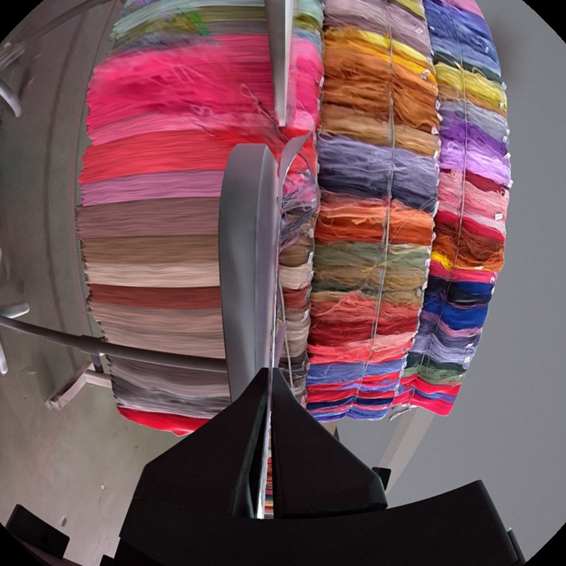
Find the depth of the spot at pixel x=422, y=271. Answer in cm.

61.5 cm

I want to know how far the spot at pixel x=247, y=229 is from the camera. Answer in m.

0.106 m

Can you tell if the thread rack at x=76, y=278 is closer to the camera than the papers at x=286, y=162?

No

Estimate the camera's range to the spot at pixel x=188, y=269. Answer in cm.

49.0 cm

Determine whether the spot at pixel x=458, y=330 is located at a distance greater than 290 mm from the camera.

Yes

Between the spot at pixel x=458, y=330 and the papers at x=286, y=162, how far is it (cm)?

79.7 cm

